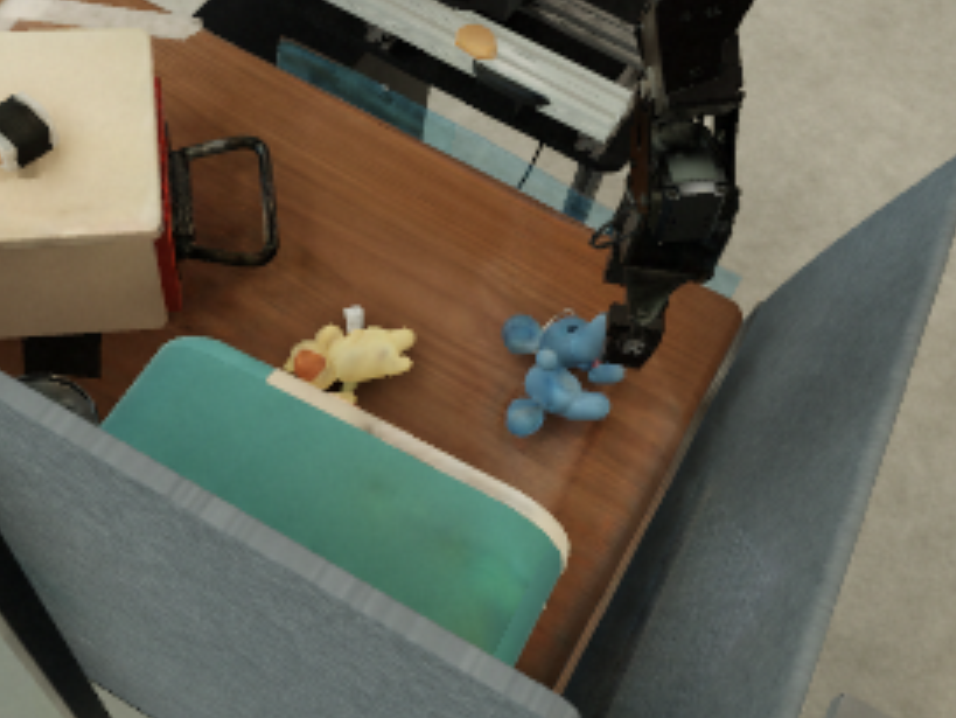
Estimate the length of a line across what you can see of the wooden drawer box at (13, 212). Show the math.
Actual size: about 17.2 cm
Endpoints: (8, 31), (17, 336)
Size in pixels = sqrt((17 - 8)^2 + (336 - 31)^2) = 305 px
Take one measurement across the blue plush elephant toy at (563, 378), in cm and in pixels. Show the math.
Actual size: about 6.4 cm
Endpoints: (559, 316), (566, 416)
Size in pixels = sqrt((566 - 559)^2 + (416 - 316)^2) = 100 px
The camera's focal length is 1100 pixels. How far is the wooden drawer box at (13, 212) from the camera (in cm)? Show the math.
Depth = focal length * actual size / size in pixels = 1100 * 17.2 / 305 = 62.0 cm
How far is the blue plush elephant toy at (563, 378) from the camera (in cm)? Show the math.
Depth = focal length * actual size / size in pixels = 1100 * 6.4 / 100 = 70.4 cm
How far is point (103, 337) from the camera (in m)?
0.660
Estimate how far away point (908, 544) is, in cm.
140.6
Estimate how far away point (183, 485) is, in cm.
32.0
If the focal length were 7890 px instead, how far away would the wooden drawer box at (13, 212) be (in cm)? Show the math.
Depth = focal length * actual size / size in pixels = 7890 * 17.2 / 305 = 444.9 cm
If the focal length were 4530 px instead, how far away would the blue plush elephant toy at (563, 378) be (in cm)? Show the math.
Depth = focal length * actual size / size in pixels = 4530 * 6.4 / 100 = 289.9 cm
